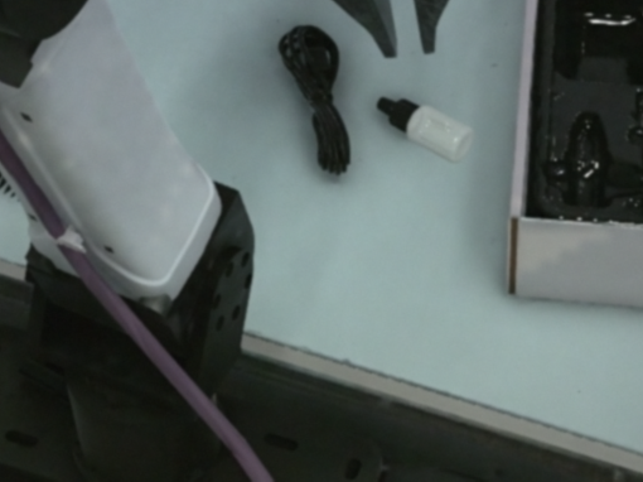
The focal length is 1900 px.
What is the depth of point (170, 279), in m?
0.730
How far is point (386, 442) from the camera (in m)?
0.896
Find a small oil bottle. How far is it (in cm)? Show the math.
Pixel: (433, 134)
Endpoints: (411, 118), (470, 150)
Apparent span = √((470 − 411)² + (150 − 118)²) = 67 px
Physical span ≈ 3.5 cm
Depth = focal length × physical span / apparent span = 1900 × 3.5 / 67 = 99.3 cm
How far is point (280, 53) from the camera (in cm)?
103.0
